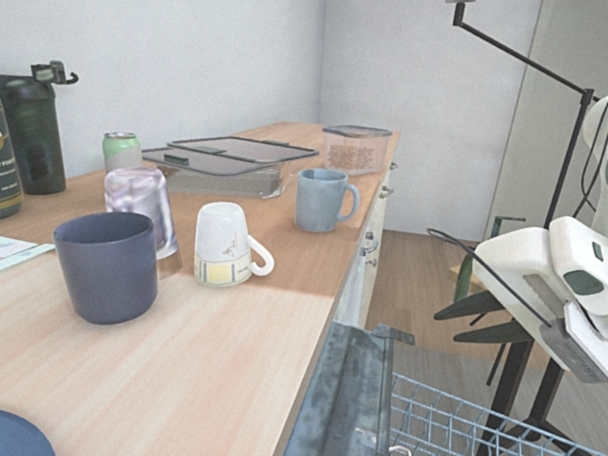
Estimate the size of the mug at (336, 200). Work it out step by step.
Actual size ≈ 10.7 cm
Edge pixels: (295, 200), (359, 200)
Size in the image = 359 - 295 = 64 px
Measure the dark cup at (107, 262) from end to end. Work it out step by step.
Actual size ≈ 12.0 cm
Edge pixels: (101, 213), (115, 324)
Size in the image = √((115 - 101)² + (324 - 213)²) = 112 px
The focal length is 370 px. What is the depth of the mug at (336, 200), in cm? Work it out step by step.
Depth = focal length × actual size / size in the image = 370 × 10.7 / 64 = 61.9 cm
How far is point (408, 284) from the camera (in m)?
2.336
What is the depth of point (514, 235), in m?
0.375
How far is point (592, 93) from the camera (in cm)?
131.1
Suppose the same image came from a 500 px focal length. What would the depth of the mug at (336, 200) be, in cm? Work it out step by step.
Depth = focal length × actual size / size in the image = 500 × 10.7 / 64 = 83.6 cm
